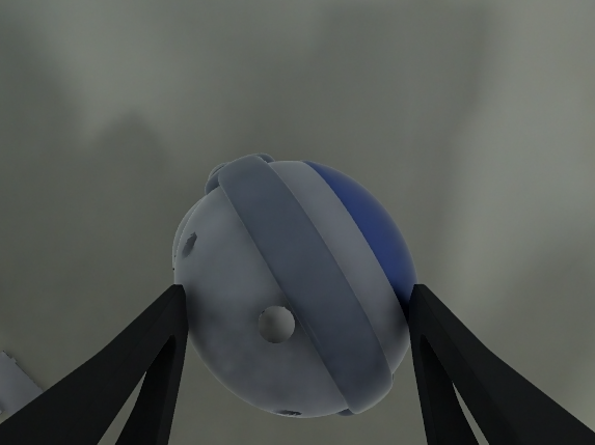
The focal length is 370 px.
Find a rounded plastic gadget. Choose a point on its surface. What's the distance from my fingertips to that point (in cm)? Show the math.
Where the fingertips would meet: at (298, 296), depth ≈ 11.9 cm
Rounded plastic gadget: at (255, 289), depth ≈ 10.4 cm
Forward = object depth - fingertip depth = 10.4 - 11.9 = -1.5 cm
Right of the fingertips ≈ -1.2 cm
Down from the fingertips ≈ -0.4 cm
Distance = √(forward² + right² + down²) = √((-1.5)² + (-1.2)² + (-0.4)²) = 2.0 cm
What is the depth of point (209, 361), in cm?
11.9
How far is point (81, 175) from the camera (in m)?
0.283
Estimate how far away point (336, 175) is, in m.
0.126
